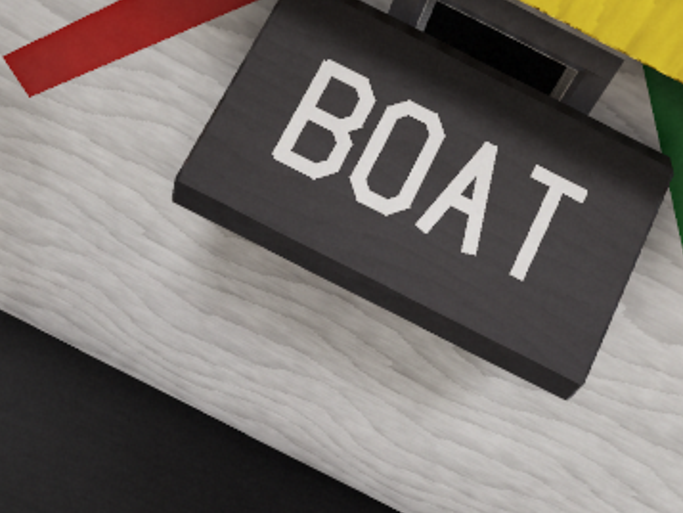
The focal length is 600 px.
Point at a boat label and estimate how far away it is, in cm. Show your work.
Location: (305, 127)
Edges: (229, 82), (627, 283)
Span in pixels = sqrt((627 - 229)^2 + (283 - 82)^2) = 446 px
Actual span: about 6.5 cm
Distance from the camera = focal length * actual span / span in pixels = 600 * 6.5 / 446 = 8.7 cm
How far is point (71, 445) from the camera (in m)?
0.146
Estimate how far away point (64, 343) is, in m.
0.164
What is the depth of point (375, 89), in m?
0.089
